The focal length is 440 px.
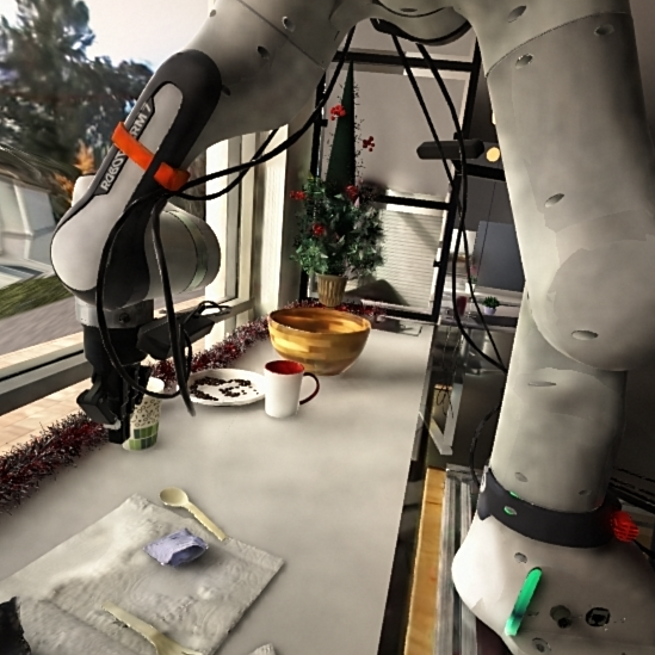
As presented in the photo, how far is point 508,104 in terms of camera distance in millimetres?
343

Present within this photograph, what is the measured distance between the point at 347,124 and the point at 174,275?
4.474 feet

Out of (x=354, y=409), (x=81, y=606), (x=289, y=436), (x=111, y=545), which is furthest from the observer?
(x=354, y=409)

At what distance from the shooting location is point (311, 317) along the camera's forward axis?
1439 mm

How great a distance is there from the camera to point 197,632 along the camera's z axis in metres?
0.481

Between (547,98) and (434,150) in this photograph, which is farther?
(434,150)

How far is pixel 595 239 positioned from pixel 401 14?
0.272 m

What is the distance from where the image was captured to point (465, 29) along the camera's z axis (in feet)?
1.441

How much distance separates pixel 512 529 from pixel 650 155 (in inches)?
13.07

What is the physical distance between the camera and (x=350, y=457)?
2.792 ft

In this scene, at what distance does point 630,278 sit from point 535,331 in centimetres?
16.0

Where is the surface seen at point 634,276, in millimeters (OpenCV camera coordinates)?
(190, -31, 254)

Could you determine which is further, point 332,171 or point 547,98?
point 332,171

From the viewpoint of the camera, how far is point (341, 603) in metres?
0.526

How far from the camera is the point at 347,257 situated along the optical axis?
1.725 metres

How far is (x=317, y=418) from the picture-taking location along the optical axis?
100.5 cm

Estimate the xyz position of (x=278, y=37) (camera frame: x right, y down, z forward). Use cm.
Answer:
(-3.9, -24.9, 39.9)
